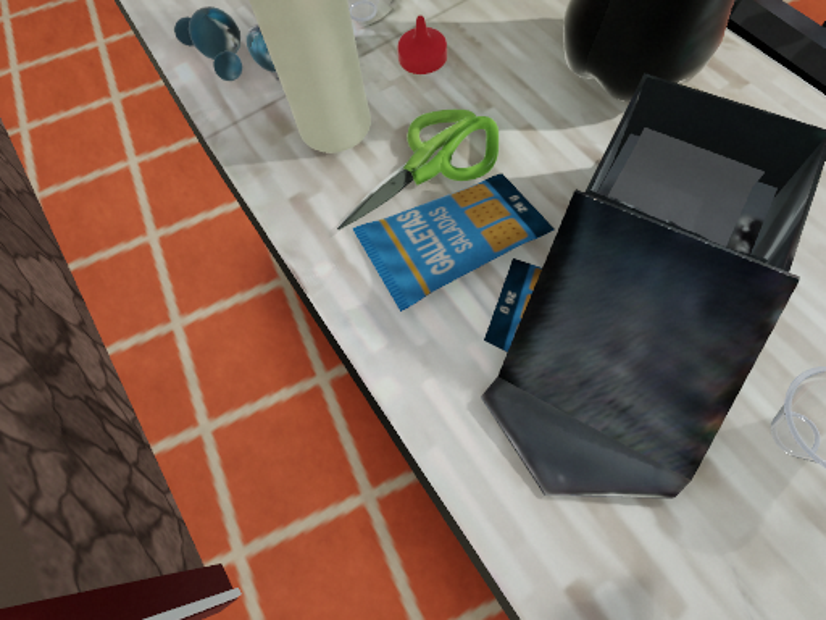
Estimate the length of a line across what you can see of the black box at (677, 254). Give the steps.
Physical span ~ 23.1 cm
Endpoints: (569, 495), (745, 105)
Span in pixels = sqrt((745 - 569)**2 + (495 - 105)**2) = 428 px
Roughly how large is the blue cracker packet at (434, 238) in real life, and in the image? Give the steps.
Physical span ~ 11.1 cm
Endpoints: (376, 270), (520, 193)
Span in pixels = sqrt((520 - 376)**2 + (270 - 193)**2) = 163 px
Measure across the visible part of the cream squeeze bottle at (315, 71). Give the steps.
Physical span ~ 5.1 cm
Endpoints: (279, 79), (359, 63)
Span in pixels = sqrt((359 - 279)**2 + (79 - 63)**2) = 82 px
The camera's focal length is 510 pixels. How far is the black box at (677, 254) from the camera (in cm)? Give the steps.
Distance = focal length * physical span / span in pixels = 510 * 23.1 / 428 = 27.5 cm
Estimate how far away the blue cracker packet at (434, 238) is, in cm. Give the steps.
Distance = focal length * physical span / span in pixels = 510 * 11.1 / 163 = 34.7 cm
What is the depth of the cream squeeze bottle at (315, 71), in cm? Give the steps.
Distance = focal length * physical span / span in pixels = 510 * 5.1 / 82 = 31.7 cm
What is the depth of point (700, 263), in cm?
24.3
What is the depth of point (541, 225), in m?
0.33
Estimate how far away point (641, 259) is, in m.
0.25
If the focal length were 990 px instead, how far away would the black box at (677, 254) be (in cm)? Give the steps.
Distance = focal length * physical span / span in pixels = 990 * 23.1 / 428 = 53.4 cm
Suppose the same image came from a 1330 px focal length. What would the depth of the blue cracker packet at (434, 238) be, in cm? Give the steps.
Distance = focal length * physical span / span in pixels = 1330 * 11.1 / 163 = 90.6 cm
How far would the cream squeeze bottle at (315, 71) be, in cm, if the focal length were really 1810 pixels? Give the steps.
Distance = focal length * physical span / span in pixels = 1810 * 5.1 / 82 = 112.6 cm
